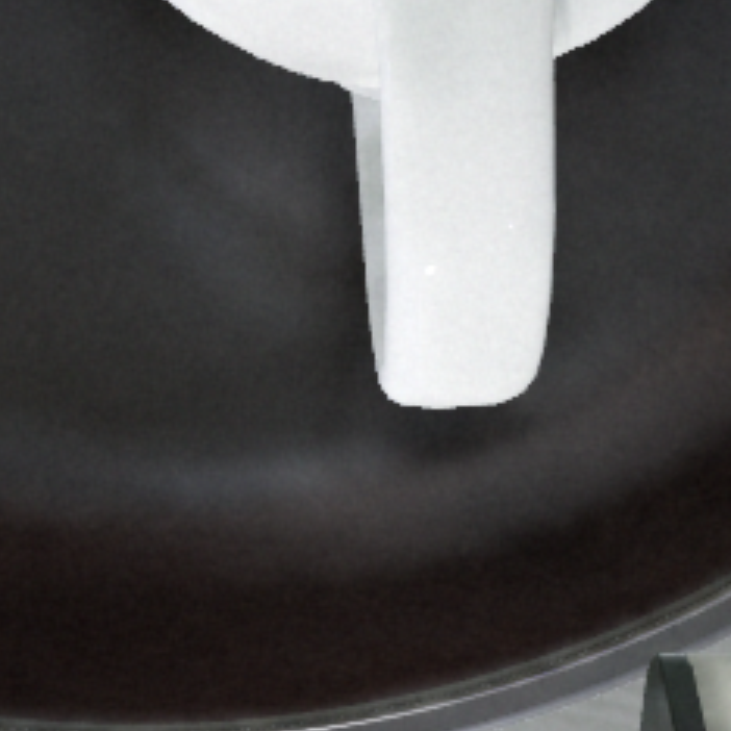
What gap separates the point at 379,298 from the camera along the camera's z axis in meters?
0.229

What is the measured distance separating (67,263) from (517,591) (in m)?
0.087

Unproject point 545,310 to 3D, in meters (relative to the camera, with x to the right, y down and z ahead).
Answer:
(0.019, -0.006, 0.185)

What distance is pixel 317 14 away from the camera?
0.198 meters

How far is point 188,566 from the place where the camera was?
254 millimetres

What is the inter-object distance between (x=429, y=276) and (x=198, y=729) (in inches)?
2.52

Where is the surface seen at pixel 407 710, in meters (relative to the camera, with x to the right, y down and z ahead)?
(0.005, 0.040, 0.207)

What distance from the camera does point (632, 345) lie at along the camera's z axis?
27.0cm

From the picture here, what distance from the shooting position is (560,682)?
0.684 ft

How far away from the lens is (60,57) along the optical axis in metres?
0.274

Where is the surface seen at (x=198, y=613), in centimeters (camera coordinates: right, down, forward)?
(-2.3, 3.4, 24.4)

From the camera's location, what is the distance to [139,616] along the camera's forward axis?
0.243 meters

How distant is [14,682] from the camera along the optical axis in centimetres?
22.2

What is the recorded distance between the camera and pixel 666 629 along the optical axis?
21.0 cm
